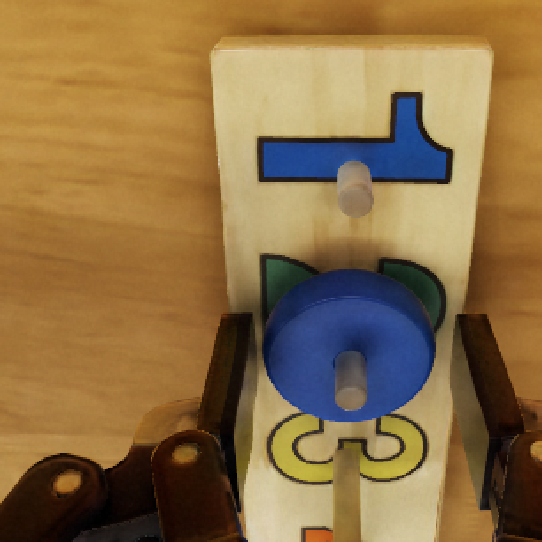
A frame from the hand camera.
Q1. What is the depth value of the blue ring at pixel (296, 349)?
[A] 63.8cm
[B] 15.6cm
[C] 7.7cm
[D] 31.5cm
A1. B

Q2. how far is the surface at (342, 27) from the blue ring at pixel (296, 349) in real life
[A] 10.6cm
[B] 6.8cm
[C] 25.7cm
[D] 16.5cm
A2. B

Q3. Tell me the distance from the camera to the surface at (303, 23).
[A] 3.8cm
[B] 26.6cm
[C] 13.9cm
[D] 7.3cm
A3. C

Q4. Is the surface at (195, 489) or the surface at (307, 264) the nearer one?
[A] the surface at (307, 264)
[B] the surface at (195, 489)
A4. B

